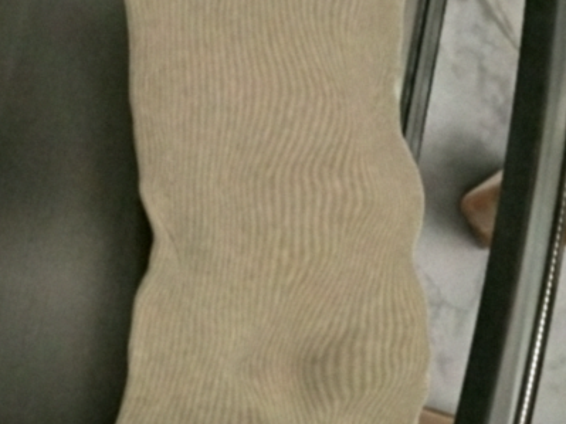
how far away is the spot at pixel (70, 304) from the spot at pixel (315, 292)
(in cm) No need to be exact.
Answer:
10
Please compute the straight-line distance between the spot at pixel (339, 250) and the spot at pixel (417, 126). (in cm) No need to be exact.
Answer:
10
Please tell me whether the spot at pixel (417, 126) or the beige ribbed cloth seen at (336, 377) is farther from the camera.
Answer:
spot at pixel (417, 126)
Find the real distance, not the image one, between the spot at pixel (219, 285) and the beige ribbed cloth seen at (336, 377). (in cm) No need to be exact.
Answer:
5
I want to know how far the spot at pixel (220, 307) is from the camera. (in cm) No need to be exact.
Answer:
14
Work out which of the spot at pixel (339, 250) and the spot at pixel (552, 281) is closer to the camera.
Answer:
spot at pixel (339, 250)
